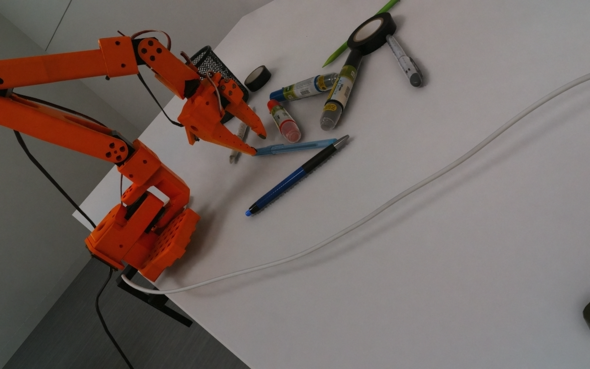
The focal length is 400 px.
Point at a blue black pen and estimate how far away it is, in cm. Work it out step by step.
Position in the image: (285, 186)
Edge pixels: (246, 215), (348, 135)
Span in pixels = √((348 − 246)² + (215 − 135)²) = 130 px
Actual span ≈ 13.7 cm
Depth = focal length × actual span ÷ span in pixels = 400 × 13.7 ÷ 130 = 42.2 cm
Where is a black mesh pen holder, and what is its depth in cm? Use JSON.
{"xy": [208, 51], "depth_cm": 63.6}
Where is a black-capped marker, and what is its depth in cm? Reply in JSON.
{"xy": [331, 110], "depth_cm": 43.3}
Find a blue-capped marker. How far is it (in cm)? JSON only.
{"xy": [311, 87], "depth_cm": 51.1}
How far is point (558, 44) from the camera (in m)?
0.31
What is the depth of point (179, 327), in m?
1.70
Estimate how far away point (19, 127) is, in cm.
36.3
